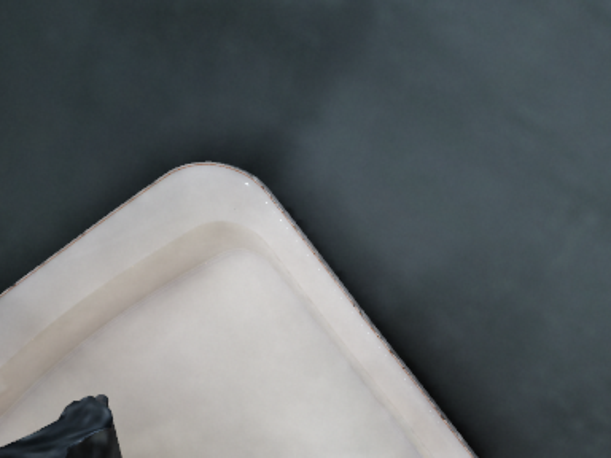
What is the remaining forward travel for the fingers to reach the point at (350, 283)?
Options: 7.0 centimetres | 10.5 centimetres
7.0 centimetres
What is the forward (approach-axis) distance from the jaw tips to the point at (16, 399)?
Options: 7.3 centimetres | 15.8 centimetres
7.3 centimetres
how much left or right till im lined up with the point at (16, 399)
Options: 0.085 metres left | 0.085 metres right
0.085 metres left
